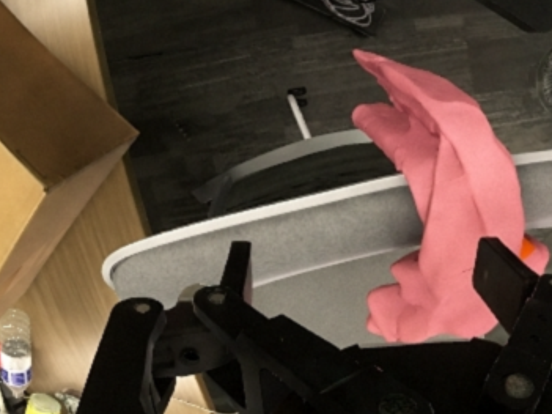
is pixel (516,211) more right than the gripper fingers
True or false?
True
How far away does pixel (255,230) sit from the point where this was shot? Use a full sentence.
The depth of pixel (255,230) is 25.4 centimeters.
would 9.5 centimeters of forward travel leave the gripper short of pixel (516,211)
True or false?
False
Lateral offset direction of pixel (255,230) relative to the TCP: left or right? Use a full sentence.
In this image, pixel (255,230) sits on the gripper's left.
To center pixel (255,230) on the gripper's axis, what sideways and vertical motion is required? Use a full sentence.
To center pixel (255,230) on the tool axis, the gripper moves 4.7 centimeters to the left and 2.6 centimeters down.
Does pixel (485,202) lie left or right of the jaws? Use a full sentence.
Relative to the end effector, pixel (485,202) falls on the right.
